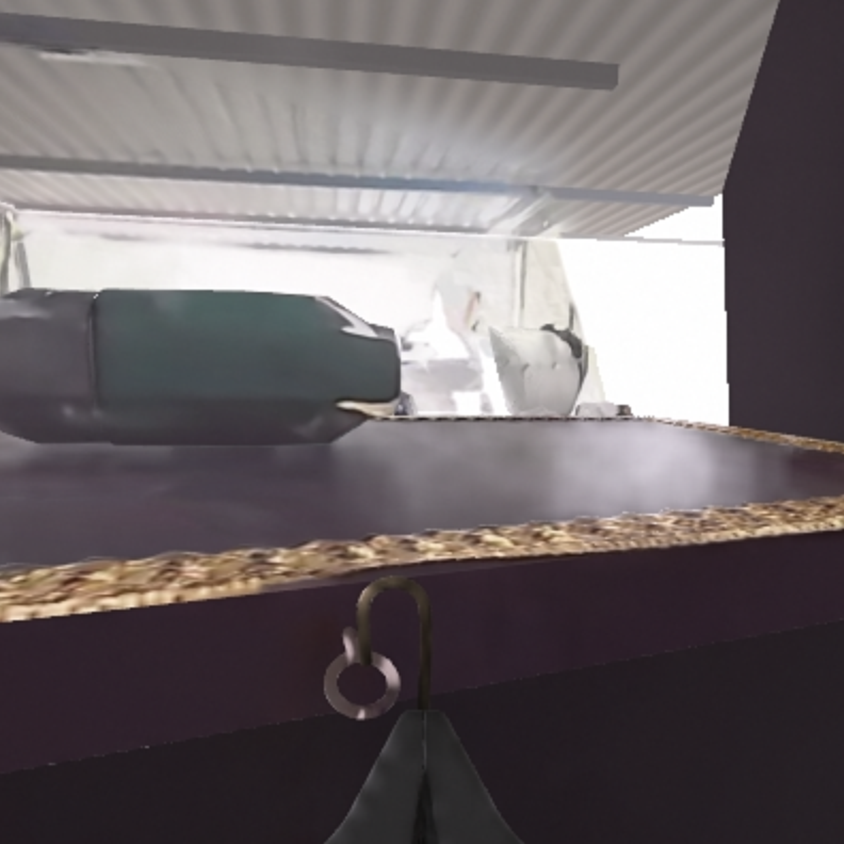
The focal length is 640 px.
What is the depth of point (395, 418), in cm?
42.2
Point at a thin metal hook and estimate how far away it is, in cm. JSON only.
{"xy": [425, 636], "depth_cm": 10.1}
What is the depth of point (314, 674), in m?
0.111
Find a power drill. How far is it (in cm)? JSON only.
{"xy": [88, 354], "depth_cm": 24.7}
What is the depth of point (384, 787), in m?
0.076
